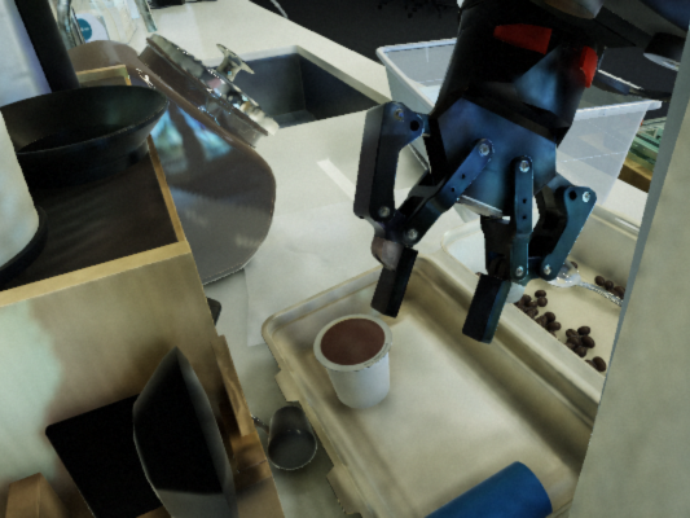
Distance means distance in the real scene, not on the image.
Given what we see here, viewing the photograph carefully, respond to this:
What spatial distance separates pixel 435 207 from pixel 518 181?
1.89 inches

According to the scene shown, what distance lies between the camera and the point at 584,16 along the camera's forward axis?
20.7cm

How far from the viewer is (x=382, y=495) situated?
0.960 ft

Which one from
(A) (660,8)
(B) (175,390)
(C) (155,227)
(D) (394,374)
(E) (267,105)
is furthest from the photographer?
(E) (267,105)

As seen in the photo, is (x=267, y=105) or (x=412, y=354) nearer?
(x=412, y=354)

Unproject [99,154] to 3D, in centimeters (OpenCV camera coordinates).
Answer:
(-9.0, -3.8, 19.7)

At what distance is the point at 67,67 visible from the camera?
277 mm

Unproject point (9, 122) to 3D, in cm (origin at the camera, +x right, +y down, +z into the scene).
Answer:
(-14.3, -5.8, 23.0)

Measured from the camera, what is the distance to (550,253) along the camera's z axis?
289 mm

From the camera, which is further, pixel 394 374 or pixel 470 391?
pixel 394 374

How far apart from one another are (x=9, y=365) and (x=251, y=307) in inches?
11.88

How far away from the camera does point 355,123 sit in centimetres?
79.8

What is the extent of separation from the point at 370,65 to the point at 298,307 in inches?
31.94

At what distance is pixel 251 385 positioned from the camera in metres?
0.376

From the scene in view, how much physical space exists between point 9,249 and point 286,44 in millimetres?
1263

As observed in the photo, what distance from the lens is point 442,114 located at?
26.1cm

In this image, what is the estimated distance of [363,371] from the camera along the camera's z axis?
316mm

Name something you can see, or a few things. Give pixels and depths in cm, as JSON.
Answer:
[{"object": "black round container", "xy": [44, 143], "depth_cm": 23.6}, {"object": "coffee pod", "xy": [370, 341], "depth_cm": 32.5}]
